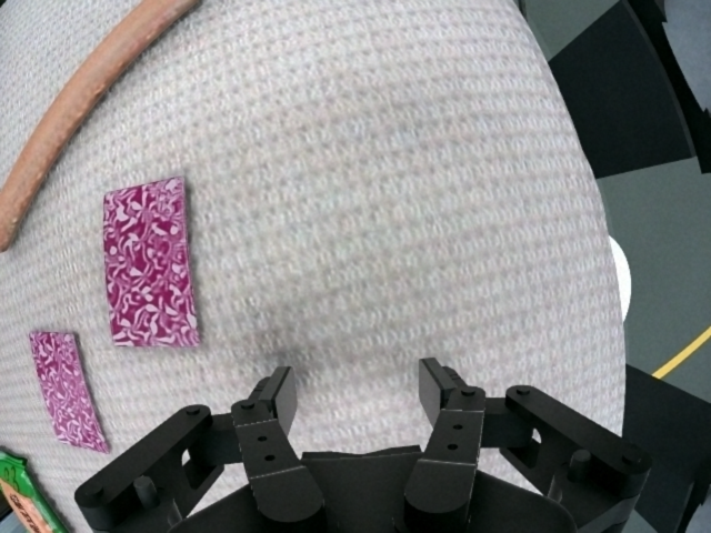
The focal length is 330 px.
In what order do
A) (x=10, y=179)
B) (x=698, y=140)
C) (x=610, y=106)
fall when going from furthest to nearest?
(x=610, y=106) → (x=698, y=140) → (x=10, y=179)

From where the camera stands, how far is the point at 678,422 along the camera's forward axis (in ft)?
0.90

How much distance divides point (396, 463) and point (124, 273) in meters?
0.16

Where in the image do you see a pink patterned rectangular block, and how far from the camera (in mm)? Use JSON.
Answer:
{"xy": [133, 221], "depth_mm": 149}

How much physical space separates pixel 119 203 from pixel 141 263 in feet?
0.12

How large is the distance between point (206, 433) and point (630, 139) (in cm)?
36.6

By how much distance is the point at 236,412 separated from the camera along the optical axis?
0.316 ft

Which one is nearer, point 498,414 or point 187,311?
point 498,414

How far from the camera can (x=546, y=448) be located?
0.07 meters

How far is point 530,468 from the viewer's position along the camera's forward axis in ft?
0.26

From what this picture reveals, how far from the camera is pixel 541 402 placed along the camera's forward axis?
87 millimetres

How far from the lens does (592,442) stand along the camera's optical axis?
0.06 meters

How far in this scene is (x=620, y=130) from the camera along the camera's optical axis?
0.736 ft

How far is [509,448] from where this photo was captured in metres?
0.09

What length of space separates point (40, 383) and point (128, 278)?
0.422ft

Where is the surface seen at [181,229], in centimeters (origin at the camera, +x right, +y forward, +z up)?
(-8.5, 14.7, 1.8)

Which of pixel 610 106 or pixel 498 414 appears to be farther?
pixel 610 106

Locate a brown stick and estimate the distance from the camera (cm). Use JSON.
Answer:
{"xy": [41, 144], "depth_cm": 12.4}

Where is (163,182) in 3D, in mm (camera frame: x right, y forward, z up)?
(-97, 146, 42)
